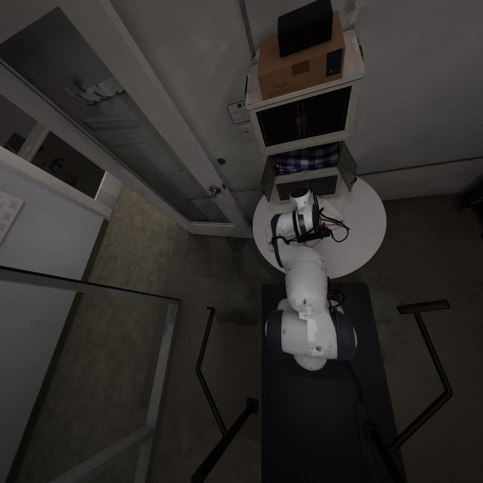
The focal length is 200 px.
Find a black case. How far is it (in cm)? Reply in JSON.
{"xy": [298, 28], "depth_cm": 67.1}
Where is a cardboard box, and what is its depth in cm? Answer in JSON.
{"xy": [276, 76], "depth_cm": 75.6}
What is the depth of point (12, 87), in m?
1.007
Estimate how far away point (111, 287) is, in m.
1.547
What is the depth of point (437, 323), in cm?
155.8
